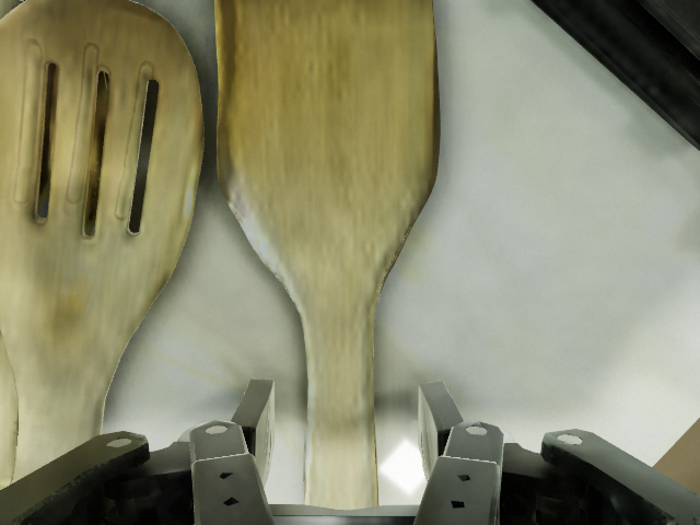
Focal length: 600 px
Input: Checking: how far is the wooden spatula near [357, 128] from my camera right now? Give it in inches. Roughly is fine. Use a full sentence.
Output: The range from the camera to the wooden spatula near [357, 128] is 7 in.
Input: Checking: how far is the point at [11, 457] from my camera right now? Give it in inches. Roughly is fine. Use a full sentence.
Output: The range from the camera to the point at [11, 457] is 7 in.
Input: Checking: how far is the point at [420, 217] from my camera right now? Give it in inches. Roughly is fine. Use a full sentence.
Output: The range from the camera to the point at [420, 217] is 7 in.
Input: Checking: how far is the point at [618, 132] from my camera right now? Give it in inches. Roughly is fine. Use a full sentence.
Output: The range from the camera to the point at [618, 132] is 7 in.
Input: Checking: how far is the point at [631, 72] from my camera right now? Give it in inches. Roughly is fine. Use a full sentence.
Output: The range from the camera to the point at [631, 72] is 7 in.
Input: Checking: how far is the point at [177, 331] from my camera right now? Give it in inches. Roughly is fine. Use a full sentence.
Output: The range from the camera to the point at [177, 331] is 7 in.
